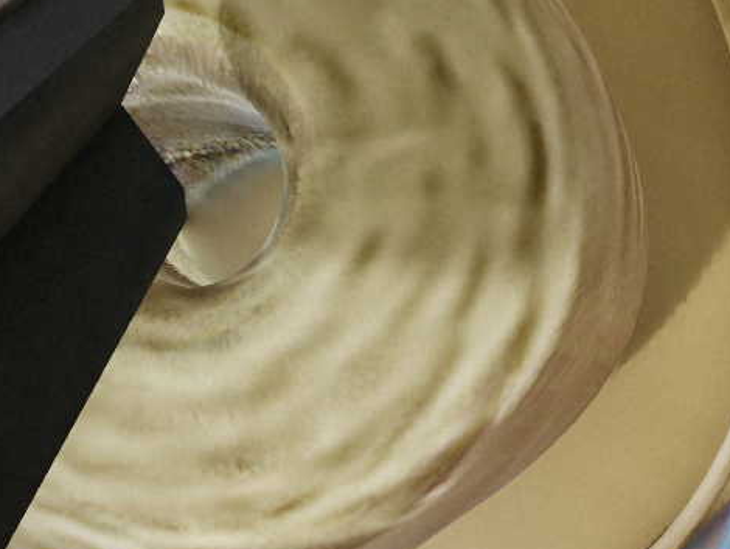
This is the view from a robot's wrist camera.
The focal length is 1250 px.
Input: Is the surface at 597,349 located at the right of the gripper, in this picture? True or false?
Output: True
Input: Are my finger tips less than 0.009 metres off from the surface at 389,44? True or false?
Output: False
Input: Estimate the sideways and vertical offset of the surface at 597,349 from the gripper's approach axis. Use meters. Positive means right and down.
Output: 0.013, 0.036
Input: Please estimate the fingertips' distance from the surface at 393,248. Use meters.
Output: 0.020
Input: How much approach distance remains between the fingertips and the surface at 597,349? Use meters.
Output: 0.020
